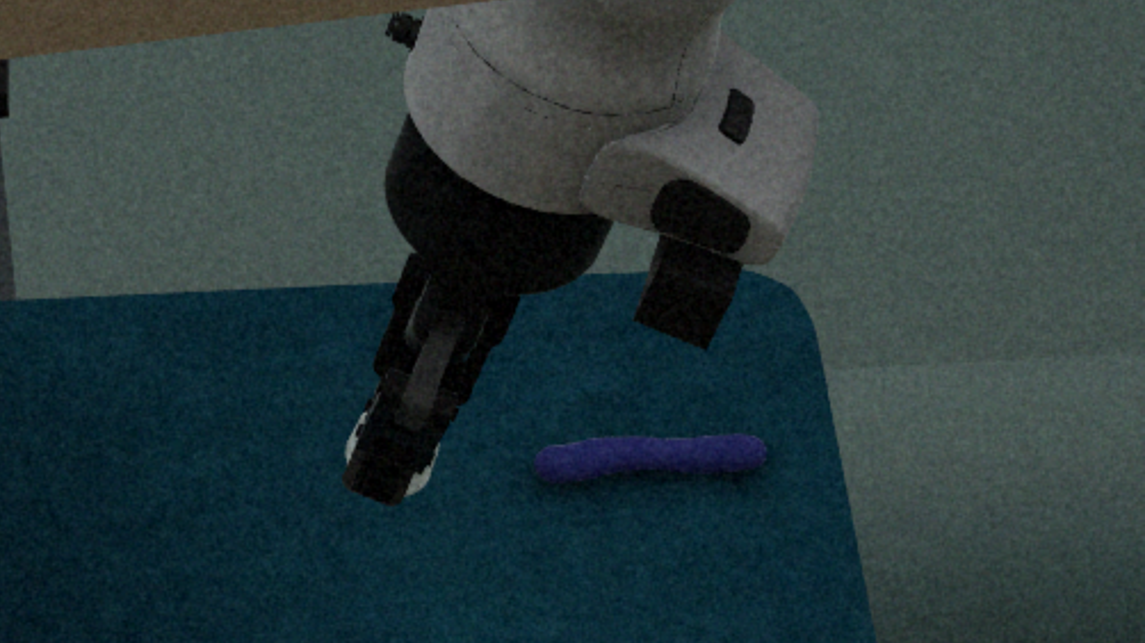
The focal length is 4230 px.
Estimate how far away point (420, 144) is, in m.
1.336
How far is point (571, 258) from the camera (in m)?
1.350
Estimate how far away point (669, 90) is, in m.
1.288
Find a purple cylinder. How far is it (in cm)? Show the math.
Pixel: (715, 450)
Edges: (534, 463), (766, 448)
Size in the image = √((766 − 534)² + (463 − 448)²) = 232 px
Real size ≈ 10.1 cm
Distance from the camera = focal length × real size ÷ size in the image = 4230 × 10.1 ÷ 232 = 184.2 cm
